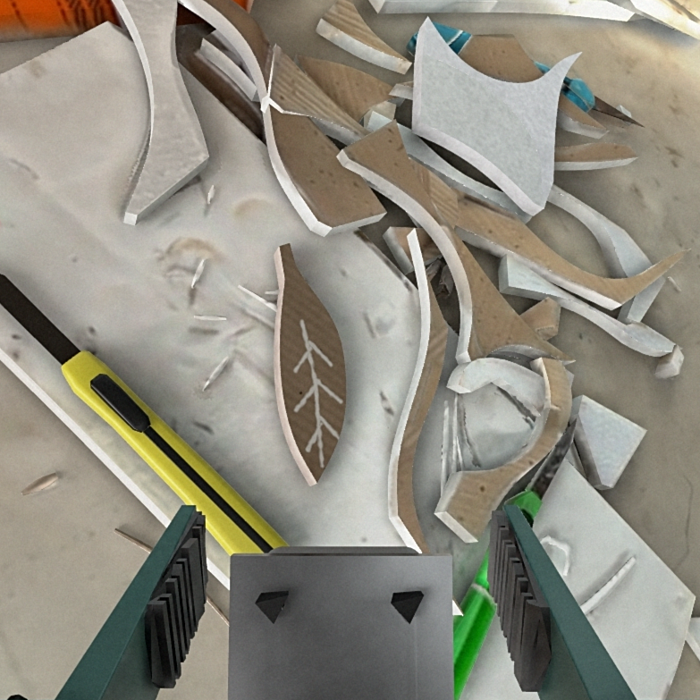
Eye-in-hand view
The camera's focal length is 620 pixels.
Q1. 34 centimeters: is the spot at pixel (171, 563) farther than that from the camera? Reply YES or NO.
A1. NO

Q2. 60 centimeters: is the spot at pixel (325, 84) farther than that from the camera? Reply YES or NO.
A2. NO

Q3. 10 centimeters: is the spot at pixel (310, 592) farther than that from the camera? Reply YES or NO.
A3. NO

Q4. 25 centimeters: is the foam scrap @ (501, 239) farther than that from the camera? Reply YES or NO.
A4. YES

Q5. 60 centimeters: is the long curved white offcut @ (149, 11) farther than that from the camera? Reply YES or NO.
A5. NO

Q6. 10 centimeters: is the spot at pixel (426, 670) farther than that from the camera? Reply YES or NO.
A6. NO

